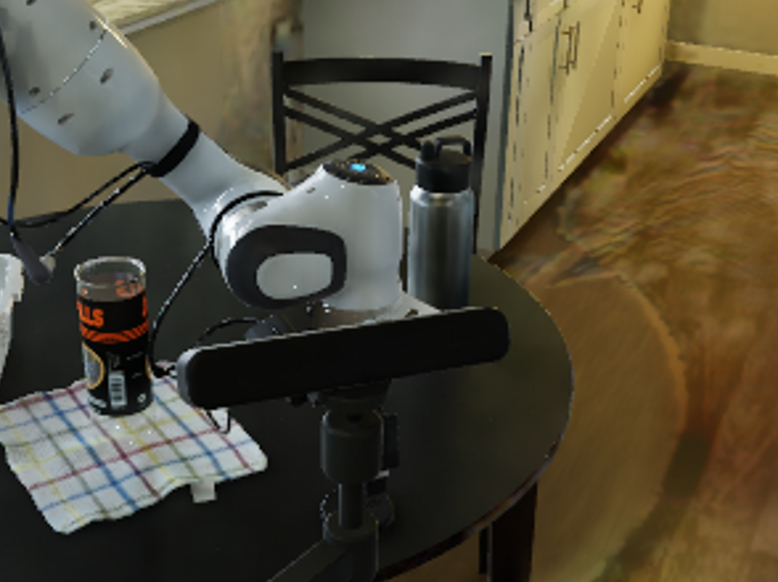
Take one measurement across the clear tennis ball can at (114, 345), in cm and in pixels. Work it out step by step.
Physical size: about 21.8 cm
Edge pixels: (108, 257), (122, 446)
Size in pixels = sqrt((122 - 108)^2 + (446 - 257)^2) = 190 px
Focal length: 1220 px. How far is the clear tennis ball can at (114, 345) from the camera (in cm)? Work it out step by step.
Distance from the camera = focal length * physical size / size in pixels = 1220 * 21.8 / 190 = 140.0 cm
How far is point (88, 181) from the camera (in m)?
2.71
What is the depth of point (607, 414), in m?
2.98
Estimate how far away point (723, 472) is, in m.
2.77
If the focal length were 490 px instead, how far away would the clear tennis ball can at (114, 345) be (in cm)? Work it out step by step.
Distance from the camera = focal length * physical size / size in pixels = 490 * 21.8 / 190 = 56.2 cm
